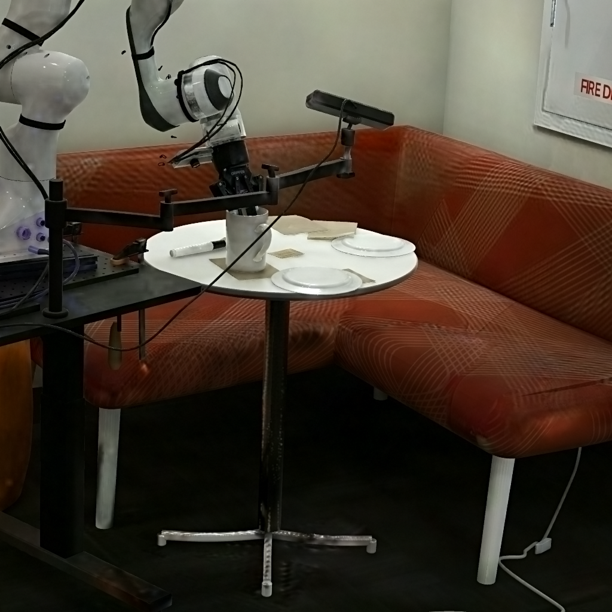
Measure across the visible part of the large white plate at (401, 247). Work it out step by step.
Real span: about 18.8 cm
Opposite edges: (331, 242), (415, 248)
Apparent span = sqrt((415 - 331)^2 + (248 - 242)^2) = 84 px
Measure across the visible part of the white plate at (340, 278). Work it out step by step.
Real span: about 18.8 cm
Opposite edges: (271, 280), (362, 280)
Apparent span = 362 - 271 = 91 px
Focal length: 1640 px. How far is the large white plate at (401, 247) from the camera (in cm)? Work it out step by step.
Distance from the camera = focal length * real span / apparent span = 1640 * 18.8 / 84 = 367.0 cm
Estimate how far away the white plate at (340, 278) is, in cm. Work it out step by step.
Distance from the camera = focal length * real span / apparent span = 1640 * 18.8 / 91 = 338.8 cm
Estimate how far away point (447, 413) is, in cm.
368.4
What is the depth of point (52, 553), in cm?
350.8
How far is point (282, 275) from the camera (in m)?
3.389
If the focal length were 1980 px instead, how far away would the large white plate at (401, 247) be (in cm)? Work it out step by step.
Distance from the camera = focal length * real span / apparent span = 1980 * 18.8 / 84 = 443.1 cm
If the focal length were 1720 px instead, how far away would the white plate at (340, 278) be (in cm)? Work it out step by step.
Distance from the camera = focal length * real span / apparent span = 1720 * 18.8 / 91 = 355.3 cm
